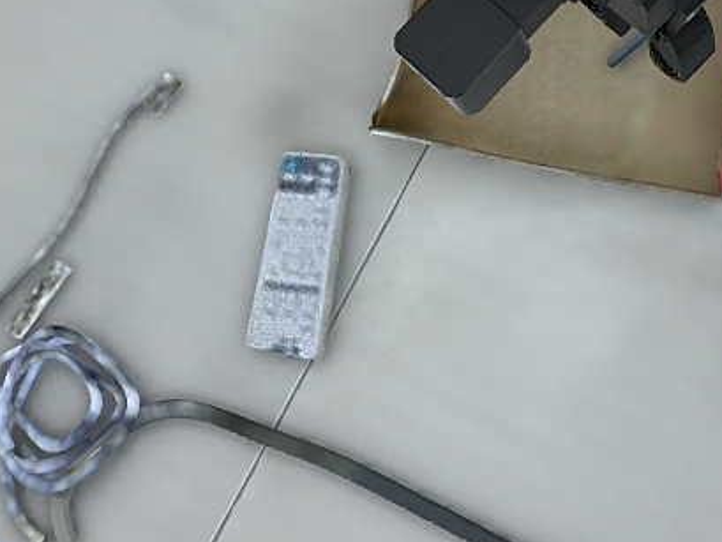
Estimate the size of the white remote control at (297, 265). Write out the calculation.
True size ≈ 13.8 cm
Edges: (283, 352), (316, 153)
Apparent size = √((316 − 283)² + (352 − 153)²) = 202 px
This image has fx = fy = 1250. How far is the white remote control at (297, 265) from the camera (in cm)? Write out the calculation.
Distance = focal length × true size / apparent size = 1250 × 13.8 / 202 = 85.4 cm
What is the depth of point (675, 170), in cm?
84.2
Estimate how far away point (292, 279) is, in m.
0.850
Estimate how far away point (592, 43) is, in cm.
86.7
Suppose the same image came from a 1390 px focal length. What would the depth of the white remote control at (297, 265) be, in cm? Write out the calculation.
Distance = focal length × true size / apparent size = 1390 × 13.8 / 202 = 95.0 cm
